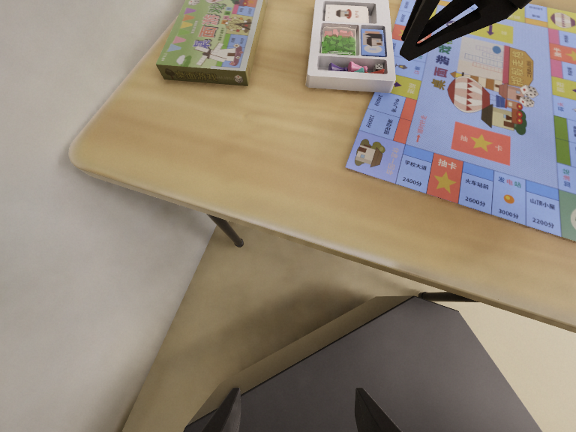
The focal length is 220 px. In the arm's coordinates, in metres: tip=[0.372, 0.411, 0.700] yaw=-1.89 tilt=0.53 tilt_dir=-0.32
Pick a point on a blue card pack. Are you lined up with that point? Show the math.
Blue card pack: at (372, 45)
Where the gripper would land: (289, 312)
Gap right in the picture ≈ 0.112 m
Gap up in the picture ≈ 0.365 m
Picture right, in the arm's axes = (cos(yaw), sin(yaw)) = (cos(-1.89), sin(-1.89)) = (-0.314, -0.949)
Picture up, in the arm's axes = (-sin(yaw), cos(yaw)) = (0.949, -0.314)
Move = gap right × picture right + gap up × picture up = 0.112 × (-0.314, -0.949) + 0.365 × (0.949, -0.314) = (0.311, -0.221) m
Goal = tip + move = (0.372, 0.411) + (0.311, -0.221) = (0.683, 0.190) m
Distance to move = √(0.311² + (-0.221)²) = 0.382 m
Lined up (within 0.02 m)? 0.382 ≥ 0.02, so no
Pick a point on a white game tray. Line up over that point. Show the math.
White game tray: at (317, 78)
Where the gripper would land: (289, 312)
Gap right in the picture ≈ 0.035 m
Gap up in the picture ≈ 0.306 m
Picture right, in the arm's axes = (cos(yaw), sin(yaw)) = (cos(-1.89), sin(-1.89)) = (-0.314, -0.949)
Picture up, in the arm's axes = (-sin(yaw), cos(yaw)) = (0.949, -0.314)
Move = gap right × picture right + gap up × picture up = 0.035 × (-0.314, -0.949) + 0.306 × (0.949, -0.314) = (0.279, -0.129) m
Goal = tip + move = (0.372, 0.411) + (0.279, -0.129) = (0.651, 0.282) m
Distance to move = √(0.279² + (-0.129)²) = 0.307 m
Lined up before the move (within 0.02 m)? 0.307 ≥ 0.02, so no
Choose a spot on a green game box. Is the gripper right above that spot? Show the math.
Green game box: at (229, 43)
Where the gripper would land: (289, 312)
Gap right in the picture ≈ -0.081 m
Gap up in the picture ≈ 0.361 m
Picture right, in the arm's axes = (cos(yaw), sin(yaw)) = (cos(-1.89), sin(-1.89)) = (-0.314, -0.949)
Picture up, in the arm's axes = (-sin(yaw), cos(yaw)) = (0.949, -0.314)
Move = gap right × picture right + gap up × picture up = -0.081 × (-0.314, -0.949) + 0.361 × (0.949, -0.314) = (0.368, -0.036) m
Goal = tip + move = (0.372, 0.411) + (0.368, -0.036) = (0.740, 0.375) m
Distance to move = √(0.368² + (-0.036)²) = 0.370 m
Lined up (within 0.02 m)? 0.370 ≥ 0.02, so no
